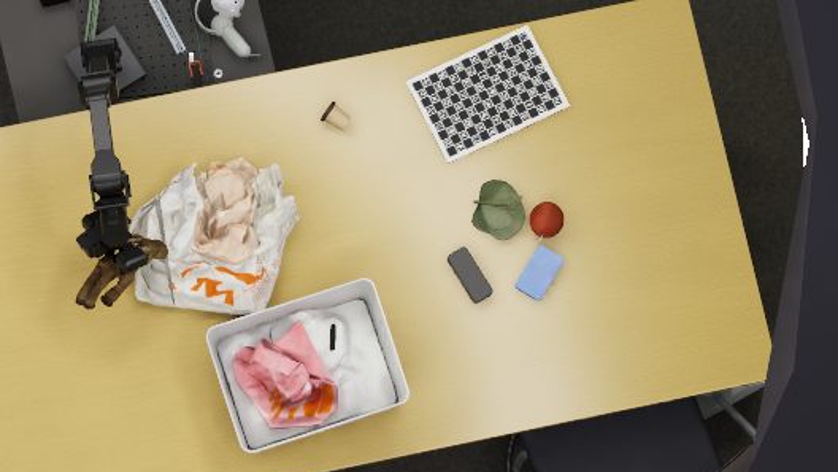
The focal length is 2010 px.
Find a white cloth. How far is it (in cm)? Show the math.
Location: (367, 386)
Endpoints: (233, 395), (380, 346)
Span in pixels = √((380 - 233)² + (395 - 346)²) = 155 px
Actual span ≈ 35.0 cm
Distance = focal length · actual span / span in pixels = 2010 · 35.0 / 155 = 453.9 cm
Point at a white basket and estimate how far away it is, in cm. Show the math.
Location: (322, 301)
Endpoints: (224, 393), (391, 337)
Span in pixels = √((391 - 224)² + (393 - 337)²) = 176 px
Actual span ≈ 39.9 cm
Distance = focal length · actual span / span in pixels = 2010 · 39.9 / 176 = 455.7 cm
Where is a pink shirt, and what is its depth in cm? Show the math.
Location: (280, 388)
Endpoints: (261, 340), (309, 425)
Span in pixels = √((309 - 261)² + (425 - 340)²) = 98 px
Actual span ≈ 21.5 cm
Distance = focal length · actual span / span in pixels = 2010 · 21.5 / 98 = 441.0 cm
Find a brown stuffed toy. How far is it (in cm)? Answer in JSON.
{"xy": [99, 274], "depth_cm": 437.3}
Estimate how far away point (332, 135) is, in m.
4.583
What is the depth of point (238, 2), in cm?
455.2
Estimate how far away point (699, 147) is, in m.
4.592
